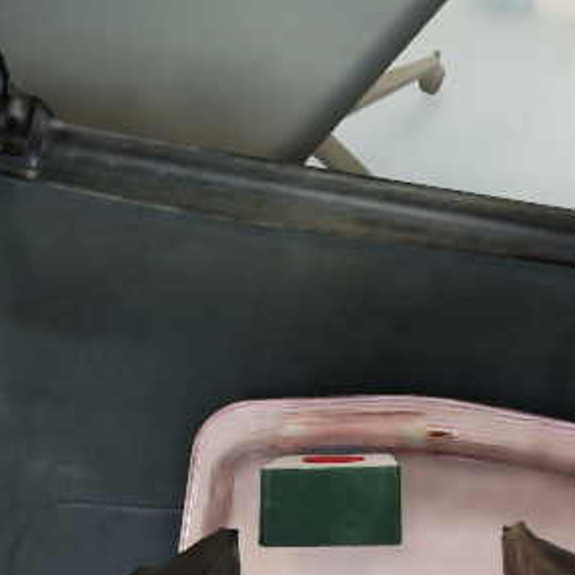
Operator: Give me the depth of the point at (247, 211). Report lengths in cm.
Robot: roughly 18.3 cm
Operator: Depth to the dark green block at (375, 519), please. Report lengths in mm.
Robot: roughly 109 mm
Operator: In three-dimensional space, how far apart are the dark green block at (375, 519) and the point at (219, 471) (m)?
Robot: roughly 0.058 m
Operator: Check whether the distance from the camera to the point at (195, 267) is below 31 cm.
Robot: yep
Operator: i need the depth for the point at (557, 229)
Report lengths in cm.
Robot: roughly 16.4 cm
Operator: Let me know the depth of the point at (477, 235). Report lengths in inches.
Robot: roughly 6.6 in
